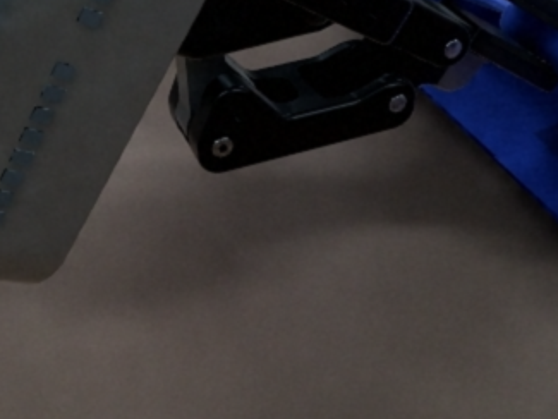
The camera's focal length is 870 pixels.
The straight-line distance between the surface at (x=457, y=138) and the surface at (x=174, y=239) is 11.5 cm.
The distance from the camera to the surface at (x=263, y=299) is 27.8 cm.
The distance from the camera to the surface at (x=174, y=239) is 30.7 cm.
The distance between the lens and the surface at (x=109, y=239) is 31.1 cm.
